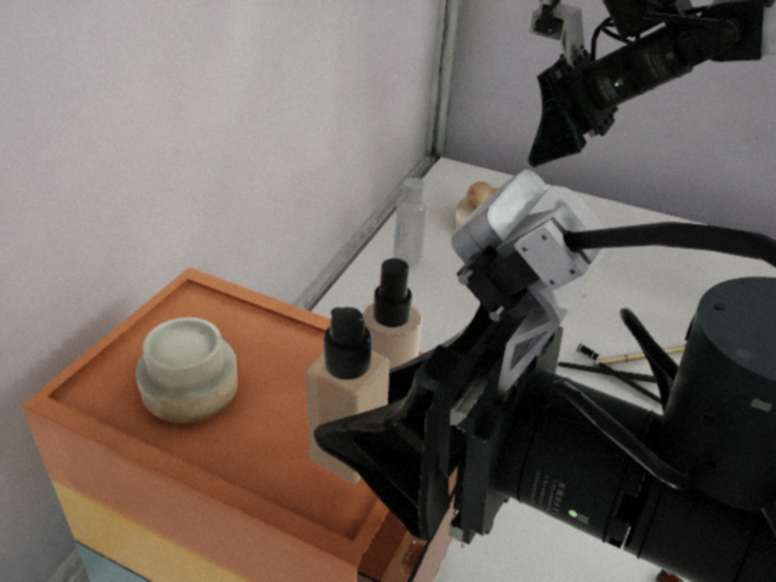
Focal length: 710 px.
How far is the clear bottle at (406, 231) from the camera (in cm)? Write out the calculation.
Actual span ≈ 3.8 cm
Edge pixels: (395, 231), (425, 233)
Span in the image = sqrt((425 - 395)^2 + (233 - 231)^2) = 30 px
Depth = focal length * actual span / span in the image = 710 * 3.8 / 30 = 89.9 cm
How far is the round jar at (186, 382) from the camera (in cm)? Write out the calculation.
Actual span ≈ 6.5 cm
Edge pixels: (186, 317), (186, 423)
Span in the image = 423 - 317 = 106 px
Depth = focal length * actual span / span in the image = 710 * 6.5 / 106 = 43.5 cm
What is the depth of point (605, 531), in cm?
27.7
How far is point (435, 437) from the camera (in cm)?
28.3
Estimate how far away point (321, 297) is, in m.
0.914
